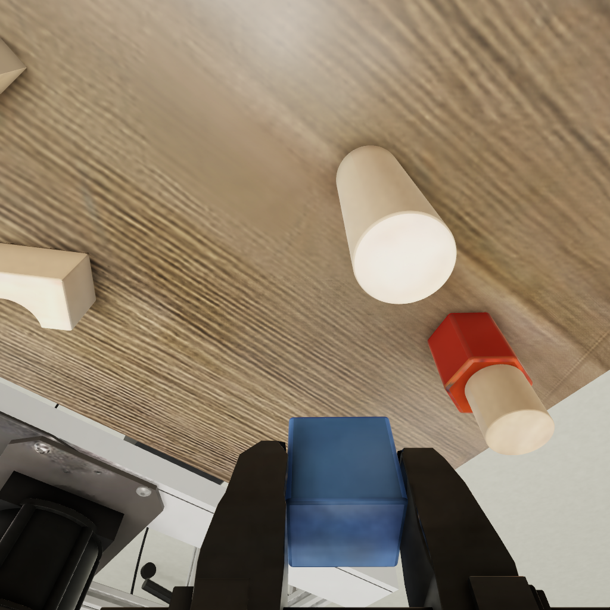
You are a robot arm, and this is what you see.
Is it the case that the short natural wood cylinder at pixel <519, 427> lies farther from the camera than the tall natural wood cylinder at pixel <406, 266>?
yes
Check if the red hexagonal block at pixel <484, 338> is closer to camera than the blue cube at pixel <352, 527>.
no
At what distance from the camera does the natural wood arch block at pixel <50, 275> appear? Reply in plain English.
Looks like 19.8 cm.
